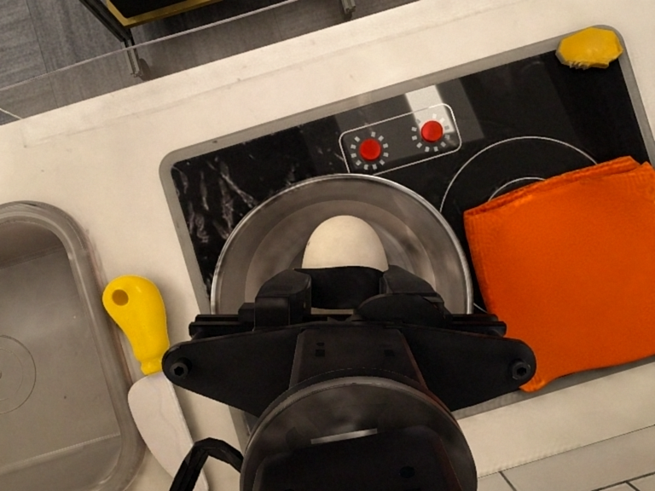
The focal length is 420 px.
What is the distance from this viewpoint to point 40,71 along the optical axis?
892mm

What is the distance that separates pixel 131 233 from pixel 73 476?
0.522ft

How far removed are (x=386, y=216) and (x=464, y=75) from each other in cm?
9.5

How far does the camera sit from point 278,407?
0.067m

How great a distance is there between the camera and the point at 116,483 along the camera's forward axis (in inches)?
9.31

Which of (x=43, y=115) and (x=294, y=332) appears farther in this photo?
(x=43, y=115)

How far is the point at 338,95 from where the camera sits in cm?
24.5

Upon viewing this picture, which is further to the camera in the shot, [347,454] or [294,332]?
[294,332]

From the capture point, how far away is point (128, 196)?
245 mm

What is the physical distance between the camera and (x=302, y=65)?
9.66 inches

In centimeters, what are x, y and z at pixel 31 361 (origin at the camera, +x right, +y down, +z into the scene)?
(-21.7, 8.5, 30.7)

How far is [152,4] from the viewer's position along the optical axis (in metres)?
0.784

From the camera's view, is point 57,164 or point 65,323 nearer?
point 57,164

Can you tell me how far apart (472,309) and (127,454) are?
206 mm

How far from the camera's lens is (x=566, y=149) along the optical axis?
240mm

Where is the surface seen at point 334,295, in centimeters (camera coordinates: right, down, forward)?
(0.3, 1.8, 15.1)

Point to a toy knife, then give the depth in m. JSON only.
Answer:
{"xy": [130, 300], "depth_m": 0.225}

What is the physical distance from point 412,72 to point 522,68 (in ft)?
0.205
